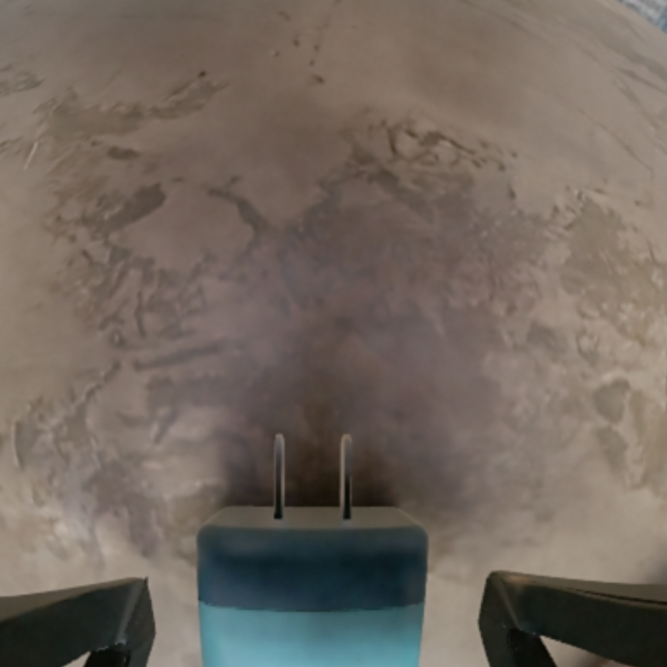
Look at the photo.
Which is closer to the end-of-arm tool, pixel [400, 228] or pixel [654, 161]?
pixel [400, 228]
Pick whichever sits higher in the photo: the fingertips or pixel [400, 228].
pixel [400, 228]
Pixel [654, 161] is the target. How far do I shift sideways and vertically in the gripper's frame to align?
13.4 cm right, 13.1 cm up
